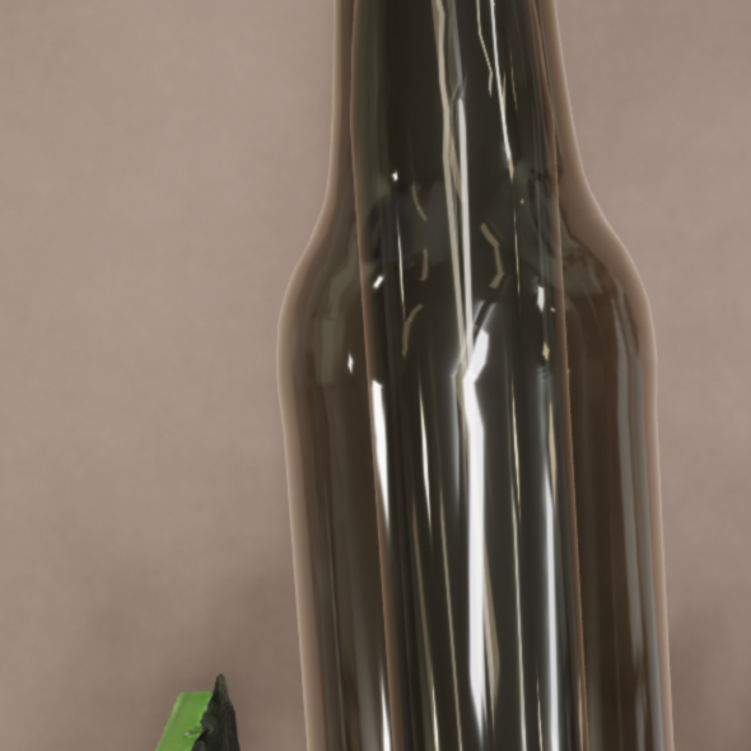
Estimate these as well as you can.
The lateral and vertical move bringing the gripper in line with the spot at pixel (23, 505) is 80 millimeters left and 10 millimeters up.
With respect to the fingers, the spot at pixel (122, 103) is located on the left.
Moving straight along its axis, the tool tip reaches the level of the spot at pixel (122, 103) after 60 millimeters.
Aligning the fingers with the spot at pixel (122, 103), as seen in the wrist camera, takes a vertical move of 73 millimeters up.
